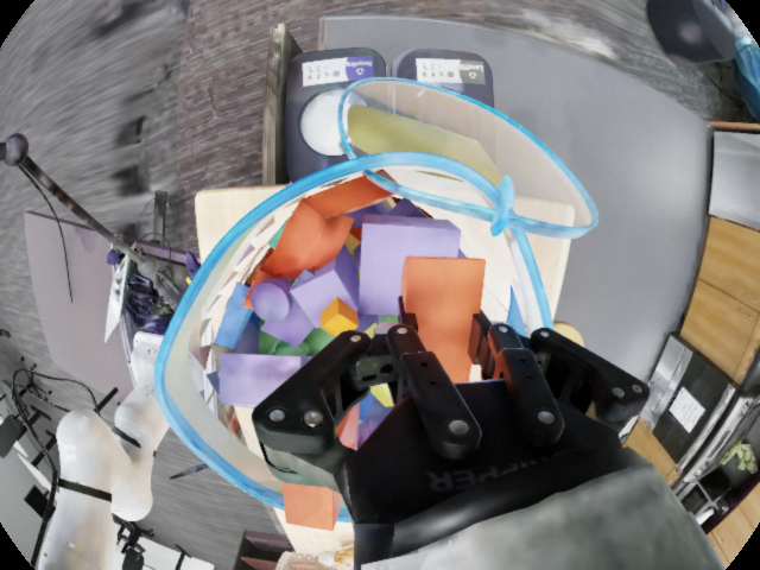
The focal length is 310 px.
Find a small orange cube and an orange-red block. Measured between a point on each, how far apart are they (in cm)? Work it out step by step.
Small orange cube: pixel (341, 315), depth ~ 21.2 cm
Orange-red block: pixel (297, 252), depth ~ 21.6 cm
Gap across the image ~ 5.5 cm
Depth gap = 21.6 - 21.2 = 0.4 cm
Distance = sqrt(gap across the image**2 + depth gap**2) = sqrt(5.5**2 + 0.4**2) = 5.5 cm
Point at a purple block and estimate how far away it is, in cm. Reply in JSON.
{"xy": [302, 327], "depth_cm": 24.4}
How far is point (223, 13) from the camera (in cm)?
96.9
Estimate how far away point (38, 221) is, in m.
0.51
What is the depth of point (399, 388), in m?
0.10
